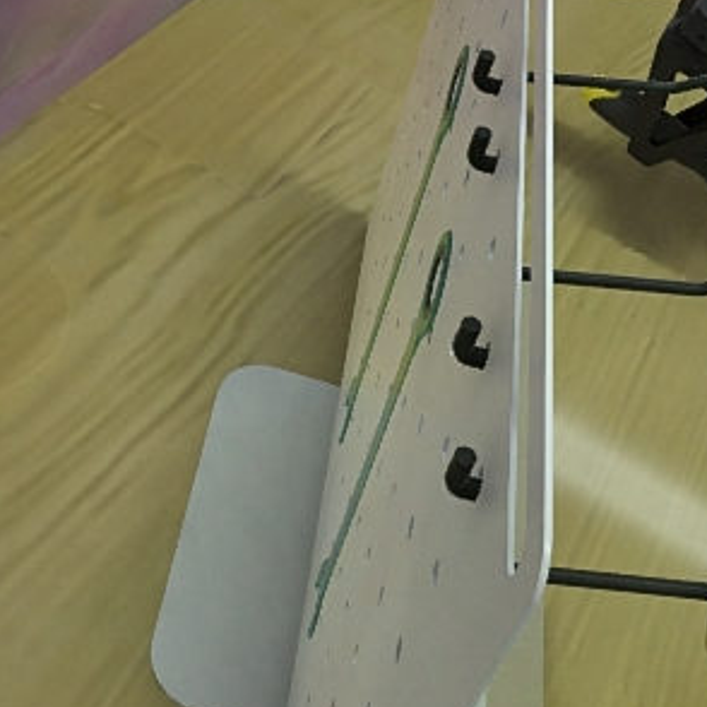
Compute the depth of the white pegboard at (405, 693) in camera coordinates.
8.1 inches.
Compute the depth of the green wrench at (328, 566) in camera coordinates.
14.8 inches.
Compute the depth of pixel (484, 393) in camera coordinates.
7.7 inches.
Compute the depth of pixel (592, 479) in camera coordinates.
20.3 inches.
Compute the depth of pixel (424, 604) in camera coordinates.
8.1 inches.
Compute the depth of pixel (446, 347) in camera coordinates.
9.7 inches.
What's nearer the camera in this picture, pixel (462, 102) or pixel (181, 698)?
Pixel (462, 102).
